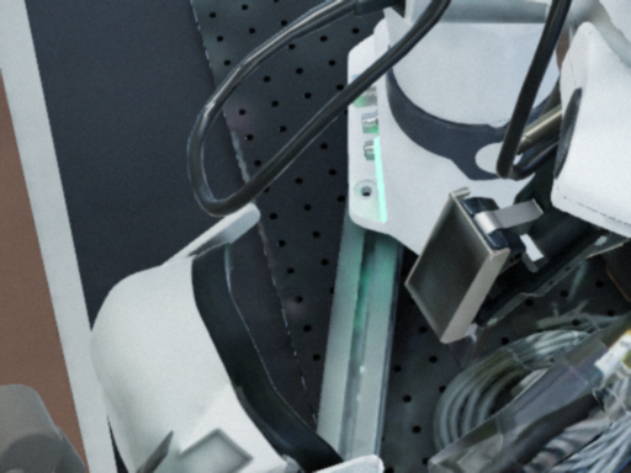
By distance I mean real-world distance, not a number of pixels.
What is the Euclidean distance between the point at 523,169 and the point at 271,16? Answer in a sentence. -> distance from the point at 523,169 to the point at 271,16 is roughly 0.91 m
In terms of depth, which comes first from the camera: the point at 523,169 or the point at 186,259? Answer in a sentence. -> From the camera's viewpoint, the closer of the point at 523,169 and the point at 186,259 is the point at 523,169.
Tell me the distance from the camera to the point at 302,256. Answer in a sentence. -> Measured from the camera, the point at 302,256 is 1.58 m away.
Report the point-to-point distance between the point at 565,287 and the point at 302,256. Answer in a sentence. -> Measured in 3D, the distance from the point at 565,287 to the point at 302,256 is 0.19 m.
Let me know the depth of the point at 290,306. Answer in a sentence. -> The point at 290,306 sits 1.56 m from the camera.
